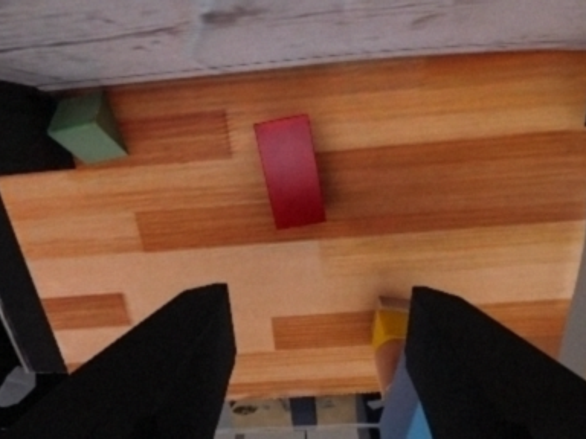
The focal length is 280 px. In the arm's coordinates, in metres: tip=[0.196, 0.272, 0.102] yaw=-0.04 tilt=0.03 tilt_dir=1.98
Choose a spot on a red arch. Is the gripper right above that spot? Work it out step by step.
Red arch: at (305, 206)
Spot straight below the gripper: (316, 222)
Offset right in the image ≈ -0.005 m
Offset up in the image ≈ 0.010 m
Image right, in the arm's axes = (cos(yaw), sin(yaw)) = (cos(-0.04), sin(-0.04)) = (0.999, -0.040)
Image up, in the arm's axes = (-sin(yaw), cos(yaw)) = (0.040, 0.999)
Move = offset right * image right + offset up * image up = -0.005 * (0.999, -0.040) + 0.010 * (0.040, 0.999) = (-0.005, 0.010) m
Target = tip + move = (0.196, 0.272) + (-0.005, 0.010) = (0.191, 0.282) m
Length of the move = sqrt((-0.005)^2 + 0.010^2) = 0.011 m
Lined up (within 0.02 m)? 0.011 < 0.02, so yes
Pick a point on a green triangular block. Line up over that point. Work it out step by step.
Green triangular block: at (86, 116)
Spot straight below the gripper: (316, 222)
Offset right in the image ≈ -0.131 m
Offset up in the image ≈ 0.059 m
Image right, in the arm's axes = (cos(yaw), sin(yaw)) = (cos(-0.04), sin(-0.04)) = (0.999, -0.040)
Image up, in the arm's axes = (-sin(yaw), cos(yaw)) = (0.040, 0.999)
Move = offset right * image right + offset up * image up = -0.131 * (0.999, -0.040) + 0.059 * (0.040, 0.999) = (-0.129, 0.064) m
Target = tip + move = (0.196, 0.272) + (-0.129, 0.064) = (0.067, 0.336) m
Length of the move = sqrt((-0.129)^2 + 0.064^2) = 0.144 m
Lined up before moving (within 0.02 m)? 0.144 >= 0.02, so no
